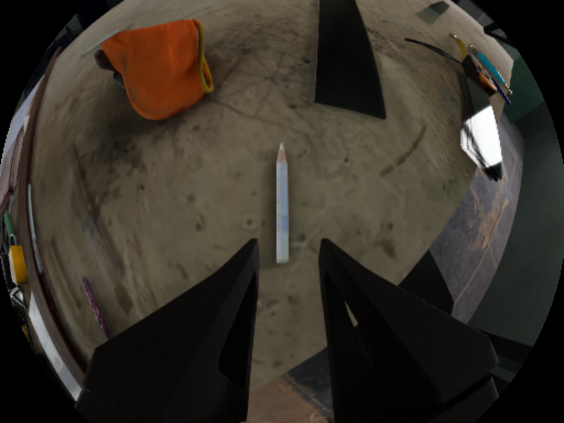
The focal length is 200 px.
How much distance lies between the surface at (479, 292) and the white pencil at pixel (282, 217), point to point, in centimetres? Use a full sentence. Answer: The Euclidean distance from the surface at (479, 292) to the white pencil at pixel (282, 217) measures 185.7 centimetres.
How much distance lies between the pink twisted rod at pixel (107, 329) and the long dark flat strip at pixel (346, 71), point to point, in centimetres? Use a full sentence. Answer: The Euclidean distance from the pink twisted rod at pixel (107, 329) to the long dark flat strip at pixel (346, 71) measures 33.5 centimetres.
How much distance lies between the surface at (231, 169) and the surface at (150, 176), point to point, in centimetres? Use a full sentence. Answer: The Euclidean distance from the surface at (231, 169) to the surface at (150, 176) measures 7.2 centimetres.
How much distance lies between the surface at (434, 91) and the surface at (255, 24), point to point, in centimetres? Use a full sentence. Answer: The Euclidean distance from the surface at (434, 91) to the surface at (255, 24) measures 24.2 centimetres.
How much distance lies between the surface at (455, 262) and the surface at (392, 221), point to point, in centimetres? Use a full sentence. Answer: The Euclidean distance from the surface at (455, 262) to the surface at (392, 221) measures 139.2 centimetres.
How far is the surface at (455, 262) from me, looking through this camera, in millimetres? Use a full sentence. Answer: The surface at (455, 262) is at a depth of 932 millimetres.
